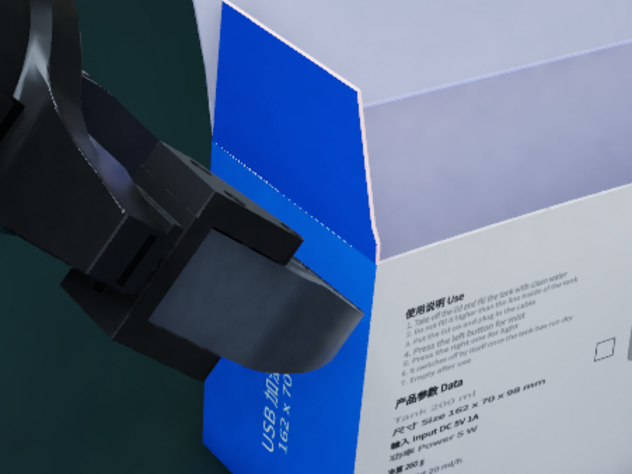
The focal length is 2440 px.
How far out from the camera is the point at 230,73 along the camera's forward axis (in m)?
0.638

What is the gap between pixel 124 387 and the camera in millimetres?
730

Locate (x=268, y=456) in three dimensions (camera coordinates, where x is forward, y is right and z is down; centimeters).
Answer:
(67.5, -1.3, 6.1)

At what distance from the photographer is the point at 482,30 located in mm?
696

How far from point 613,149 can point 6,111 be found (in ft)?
0.886

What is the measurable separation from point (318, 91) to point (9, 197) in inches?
4.21

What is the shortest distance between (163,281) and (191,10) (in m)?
0.441

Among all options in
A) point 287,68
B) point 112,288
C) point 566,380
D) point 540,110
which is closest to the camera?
point 112,288

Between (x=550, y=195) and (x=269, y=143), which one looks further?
(x=550, y=195)

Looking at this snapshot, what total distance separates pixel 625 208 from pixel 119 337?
0.180 meters

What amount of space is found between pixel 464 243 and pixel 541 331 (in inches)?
1.83

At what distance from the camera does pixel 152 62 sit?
91.4cm

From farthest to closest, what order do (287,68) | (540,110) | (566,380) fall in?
(540,110) → (566,380) → (287,68)

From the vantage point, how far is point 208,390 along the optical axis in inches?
27.41

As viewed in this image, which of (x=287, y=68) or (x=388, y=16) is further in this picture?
(x=388, y=16)

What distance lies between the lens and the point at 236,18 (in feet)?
2.059

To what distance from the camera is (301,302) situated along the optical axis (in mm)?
555

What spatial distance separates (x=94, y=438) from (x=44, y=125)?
0.199 metres

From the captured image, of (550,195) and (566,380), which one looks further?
(550,195)

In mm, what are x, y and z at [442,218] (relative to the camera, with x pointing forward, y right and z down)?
(717, 37, -6)

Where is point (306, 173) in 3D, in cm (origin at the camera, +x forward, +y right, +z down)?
(62.1, -0.2, -1.6)

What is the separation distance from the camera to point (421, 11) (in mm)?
683

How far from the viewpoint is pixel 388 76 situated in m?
0.682
